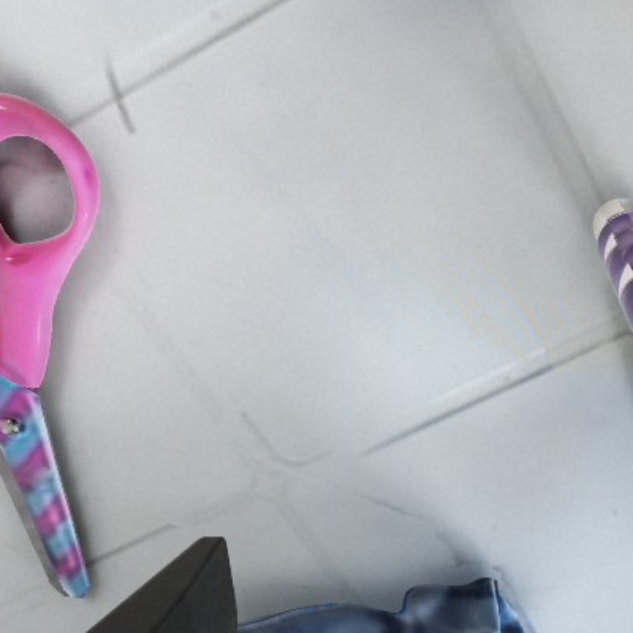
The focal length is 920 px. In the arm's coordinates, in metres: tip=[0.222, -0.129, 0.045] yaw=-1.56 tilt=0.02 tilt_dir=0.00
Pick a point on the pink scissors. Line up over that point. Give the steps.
Pink scissors: pixel (19, 453)
Going straight down, the gripper lands at: (446, 272)
Gap right in the picture ≈ -0.096 m
Gap up in the picture ≈ -0.040 m
Picture right, in the arm's axes = (cos(yaw), sin(yaw)) = (cos(-1.56), sin(-1.56)) = (0.011, -1.000)
Picture up, in the arm's axes = (-sin(yaw), cos(yaw)) = (1.000, 0.011)
Move = gap right × picture right + gap up × picture up = -0.096 × (0.011, -1.000) + (-0.040) × (1.000, 0.011) = (-0.041, 0.096) m
New position = tip + move = (0.222, -0.129) + (-0.041, 0.096) = (0.181, -0.033) m
Length of the move = √((-0.041)² + 0.096²) = 0.104 m
Lined up already (within 0.02 m)? 0.104 ≥ 0.02, so no
